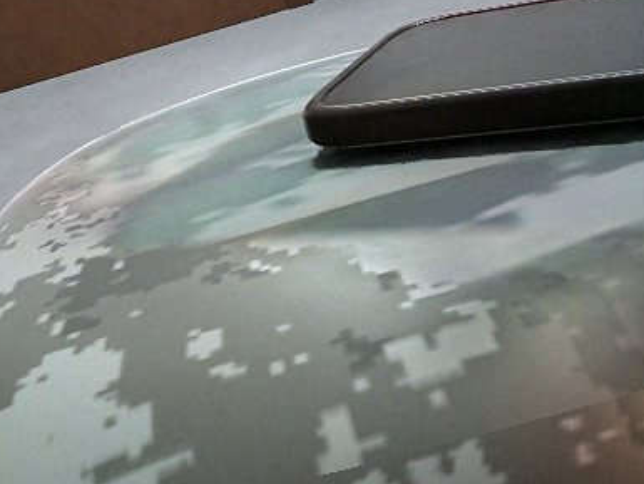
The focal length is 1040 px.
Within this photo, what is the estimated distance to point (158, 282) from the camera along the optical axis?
0.23 metres

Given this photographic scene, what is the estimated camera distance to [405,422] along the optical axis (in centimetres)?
16.2

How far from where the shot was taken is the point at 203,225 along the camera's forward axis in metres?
0.26

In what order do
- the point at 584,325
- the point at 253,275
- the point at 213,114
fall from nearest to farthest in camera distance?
1. the point at 584,325
2. the point at 253,275
3. the point at 213,114

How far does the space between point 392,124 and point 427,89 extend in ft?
0.04

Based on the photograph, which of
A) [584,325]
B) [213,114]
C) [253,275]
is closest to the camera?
[584,325]

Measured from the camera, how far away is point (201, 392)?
17.8 centimetres

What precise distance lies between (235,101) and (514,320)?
22.2cm

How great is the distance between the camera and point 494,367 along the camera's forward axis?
0.17 m

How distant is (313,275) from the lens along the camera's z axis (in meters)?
0.21

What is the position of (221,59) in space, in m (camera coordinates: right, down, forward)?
(-0.222, -0.404, 2.299)

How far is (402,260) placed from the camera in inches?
8.06

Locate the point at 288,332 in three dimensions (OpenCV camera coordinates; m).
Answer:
(-0.006, 0.016, 0.188)

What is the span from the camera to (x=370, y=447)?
161mm

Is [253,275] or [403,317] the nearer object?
[403,317]

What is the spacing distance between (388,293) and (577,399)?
0.04m

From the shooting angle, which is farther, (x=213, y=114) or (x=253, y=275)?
(x=213, y=114)

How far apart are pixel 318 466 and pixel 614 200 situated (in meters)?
0.09

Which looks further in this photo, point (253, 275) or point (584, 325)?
point (253, 275)

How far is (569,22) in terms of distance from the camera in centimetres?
28.3

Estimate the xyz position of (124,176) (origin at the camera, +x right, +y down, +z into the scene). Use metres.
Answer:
(-0.060, -0.020, 0.318)

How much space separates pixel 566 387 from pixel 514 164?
87 millimetres

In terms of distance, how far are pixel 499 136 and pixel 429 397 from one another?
0.11 m
